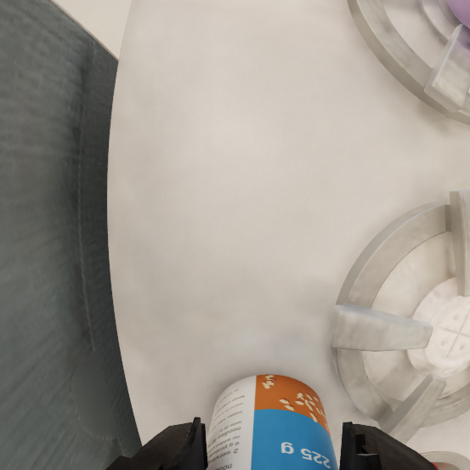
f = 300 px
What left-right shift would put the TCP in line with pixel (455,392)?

Right 0.112 m.

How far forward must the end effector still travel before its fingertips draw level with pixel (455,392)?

0.054 m.

